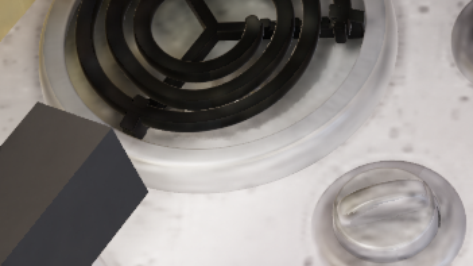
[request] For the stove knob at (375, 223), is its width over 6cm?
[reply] No
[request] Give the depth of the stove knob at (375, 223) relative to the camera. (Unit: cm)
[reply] 84.4cm
